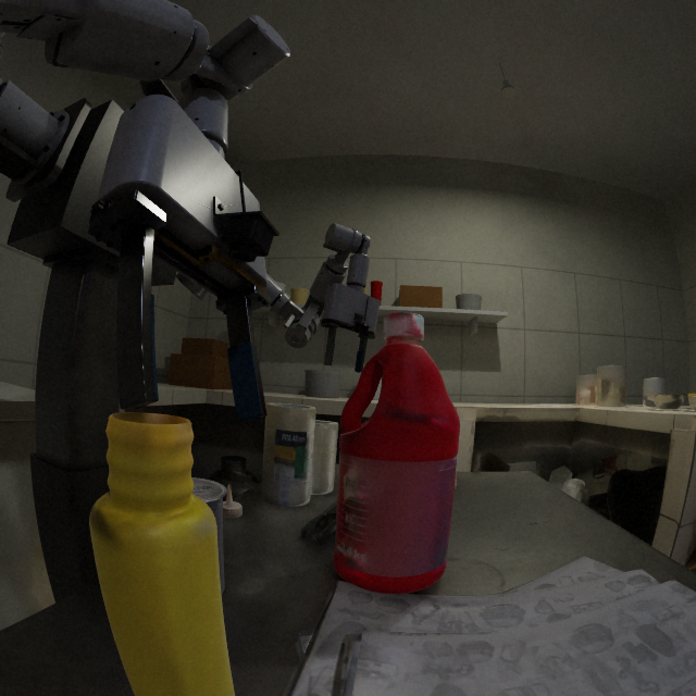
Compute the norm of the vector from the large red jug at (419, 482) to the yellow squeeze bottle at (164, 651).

I get 0.263 metres.

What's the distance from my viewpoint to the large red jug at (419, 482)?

Roughly 0.307 metres from the viewpoint.

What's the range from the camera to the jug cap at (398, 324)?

0.374 metres, roughly.

